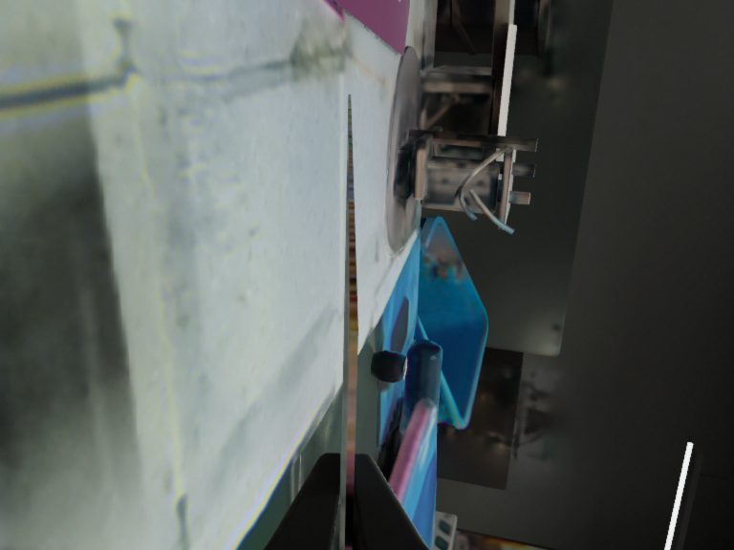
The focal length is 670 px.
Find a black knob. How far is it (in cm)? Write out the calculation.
Position in the image: (387, 370)
Opposite edges: (370, 363), (406, 369)
Size in the image = sqrt((406 - 370)^2 + (369 - 363)^2) = 36 px
Real size ≈ 5.3 cm
Distance from the camera = focal length * real size / size in the image = 670 * 5.3 / 36 = 98.6 cm
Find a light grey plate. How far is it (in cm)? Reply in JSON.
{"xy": [350, 389], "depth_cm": 8.6}
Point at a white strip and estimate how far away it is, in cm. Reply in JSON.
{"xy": [503, 106], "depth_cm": 103.4}
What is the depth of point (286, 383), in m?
0.559
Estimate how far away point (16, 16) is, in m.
0.232
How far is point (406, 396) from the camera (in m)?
1.353
